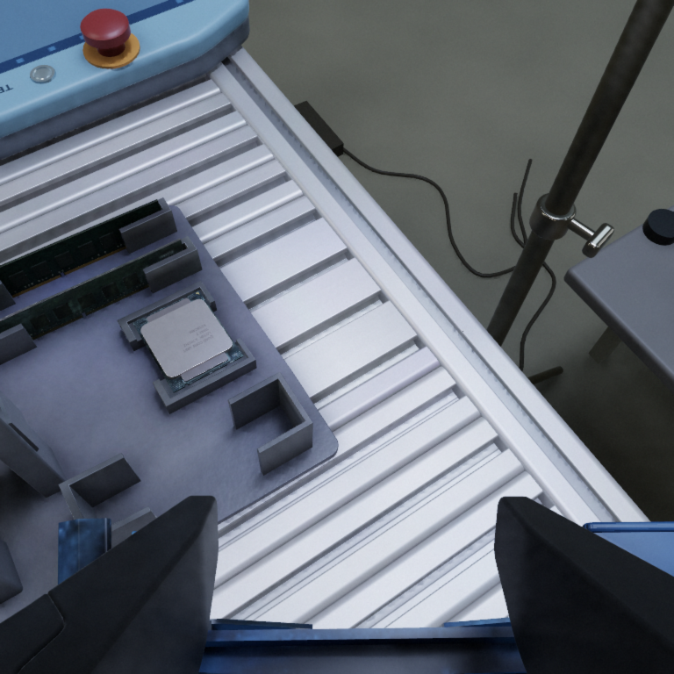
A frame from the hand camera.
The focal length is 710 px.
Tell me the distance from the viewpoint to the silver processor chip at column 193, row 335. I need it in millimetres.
Looks like 419 millimetres.
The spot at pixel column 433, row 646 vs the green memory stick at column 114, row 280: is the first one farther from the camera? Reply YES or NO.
NO
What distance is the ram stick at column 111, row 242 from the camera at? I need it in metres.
Its depth is about 0.451 metres.
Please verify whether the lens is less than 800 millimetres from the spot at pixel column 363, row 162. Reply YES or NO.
NO
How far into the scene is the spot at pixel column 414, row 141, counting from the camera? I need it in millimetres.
Estimated at 1418 millimetres.
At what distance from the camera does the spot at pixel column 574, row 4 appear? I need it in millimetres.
1641 millimetres.
